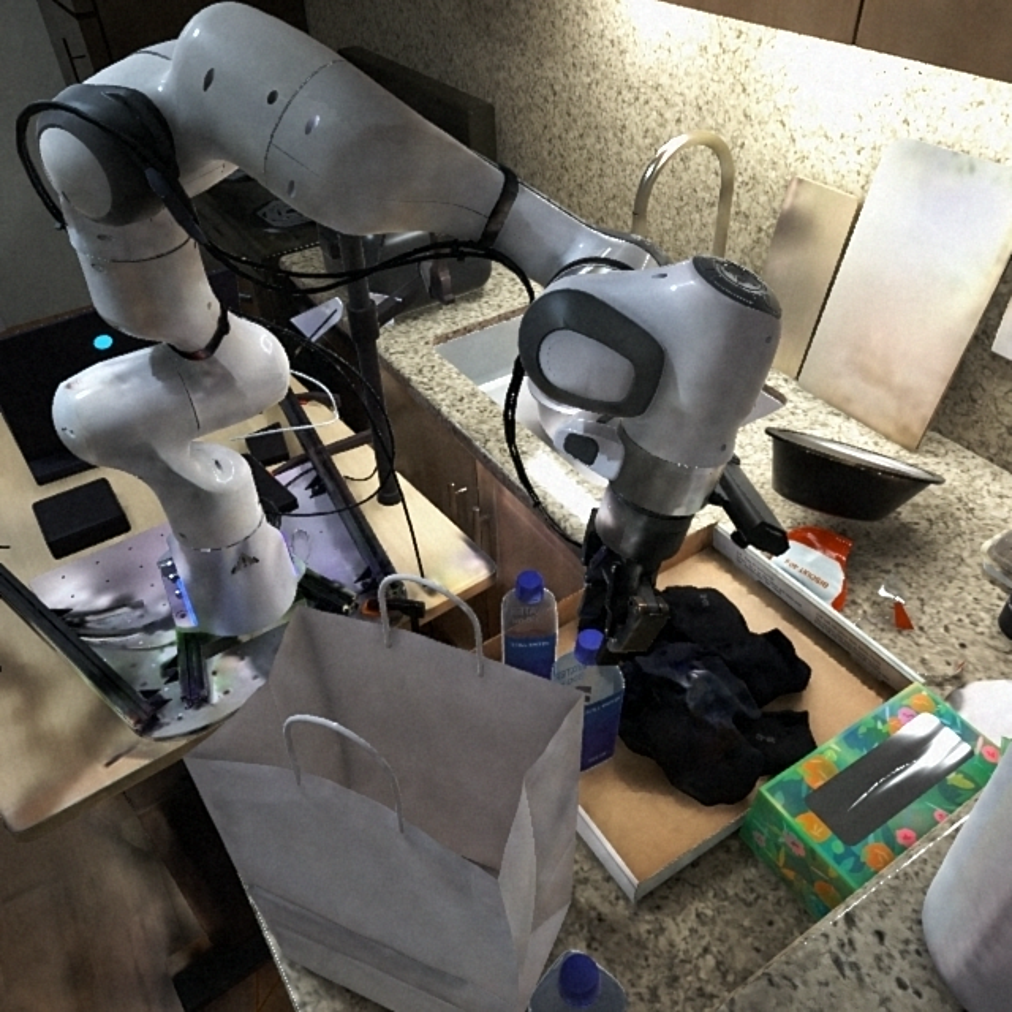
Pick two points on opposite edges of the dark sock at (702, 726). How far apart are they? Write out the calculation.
Physical size ≈ 17.9 cm
Opposite edges: (654, 650), (747, 796)
Size in pixels = √((747 − 654)² + (796 − 650)²) = 173 px
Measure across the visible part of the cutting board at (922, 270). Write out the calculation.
Physical size ≈ 40.9 cm
Opposite edges: (864, 426), (967, 153)
Size in pixels = √((967 − 864)² + (426 − 153)²) = 292 px
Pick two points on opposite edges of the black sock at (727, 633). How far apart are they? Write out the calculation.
Physical size ≈ 18.3 cm
Opposite edges: (675, 592), (801, 692)
Size in pixels = √((801 − 675)² + (692 − 592)²) = 161 px
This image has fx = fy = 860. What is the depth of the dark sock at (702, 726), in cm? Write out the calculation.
Depth = focal length × physical size ÷ size in pixels = 860 × 17.9 ÷ 173 = 89.0 cm
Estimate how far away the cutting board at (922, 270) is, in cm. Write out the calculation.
Depth = focal length × physical size ÷ size in pixels = 860 × 40.9 ÷ 292 = 120.5 cm
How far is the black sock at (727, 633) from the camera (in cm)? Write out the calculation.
Depth = focal length × physical size ÷ size in pixels = 860 × 18.3 ÷ 161 = 97.8 cm
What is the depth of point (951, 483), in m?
1.265
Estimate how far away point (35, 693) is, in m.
1.132
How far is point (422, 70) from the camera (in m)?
2.284
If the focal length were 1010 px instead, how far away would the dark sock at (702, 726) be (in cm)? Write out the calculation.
Depth = focal length × physical size ÷ size in pixels = 1010 × 17.9 ÷ 173 = 104.5 cm
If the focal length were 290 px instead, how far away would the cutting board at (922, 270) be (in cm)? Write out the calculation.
Depth = focal length × physical size ÷ size in pixels = 290 × 40.9 ÷ 292 = 40.6 cm
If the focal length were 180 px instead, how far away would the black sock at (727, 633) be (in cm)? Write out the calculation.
Depth = focal length × physical size ÷ size in pixels = 180 × 18.3 ÷ 161 = 20.5 cm
